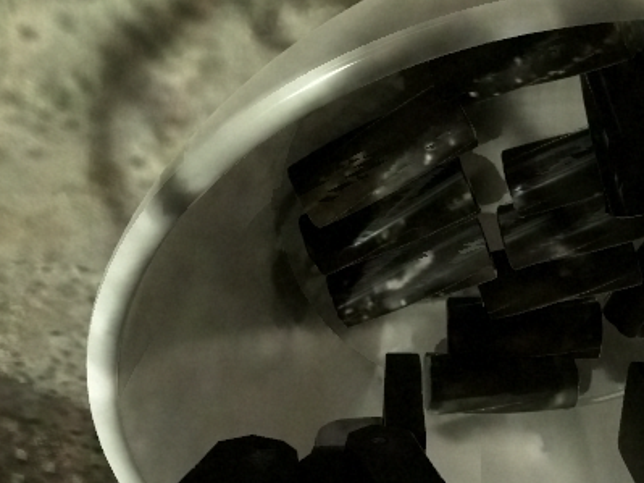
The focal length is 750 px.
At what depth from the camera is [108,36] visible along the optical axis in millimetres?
167

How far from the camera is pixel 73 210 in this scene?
0.650ft

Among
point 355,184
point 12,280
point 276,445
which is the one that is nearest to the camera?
point 276,445

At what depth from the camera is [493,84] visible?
139mm

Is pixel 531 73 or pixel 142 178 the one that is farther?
pixel 142 178

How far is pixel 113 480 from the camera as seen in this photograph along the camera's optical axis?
27.3cm

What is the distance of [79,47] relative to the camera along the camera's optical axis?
0.17m

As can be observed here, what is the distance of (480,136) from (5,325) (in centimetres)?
14.8

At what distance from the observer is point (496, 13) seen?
7.3 centimetres

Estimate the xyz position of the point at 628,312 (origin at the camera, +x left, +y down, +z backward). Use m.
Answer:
(-0.074, 0.017, -0.175)

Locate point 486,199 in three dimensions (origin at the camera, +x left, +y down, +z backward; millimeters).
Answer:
(-39, -10, -175)

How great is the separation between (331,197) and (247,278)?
0.082 feet

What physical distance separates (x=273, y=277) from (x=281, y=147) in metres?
0.03

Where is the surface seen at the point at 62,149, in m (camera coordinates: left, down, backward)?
(0.062, -0.022, -0.186)

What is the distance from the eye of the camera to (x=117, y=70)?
0.17 m

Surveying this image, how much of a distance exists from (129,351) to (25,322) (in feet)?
0.40

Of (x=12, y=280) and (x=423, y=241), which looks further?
(x=12, y=280)

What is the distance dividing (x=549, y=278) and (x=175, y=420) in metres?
0.09

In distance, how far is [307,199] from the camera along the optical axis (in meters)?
0.15

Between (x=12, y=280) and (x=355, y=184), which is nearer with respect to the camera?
(x=355, y=184)

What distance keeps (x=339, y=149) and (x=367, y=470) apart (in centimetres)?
6.8

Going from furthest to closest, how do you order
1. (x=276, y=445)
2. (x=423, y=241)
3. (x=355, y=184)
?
1. (x=423, y=241)
2. (x=355, y=184)
3. (x=276, y=445)

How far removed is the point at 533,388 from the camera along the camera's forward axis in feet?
0.60
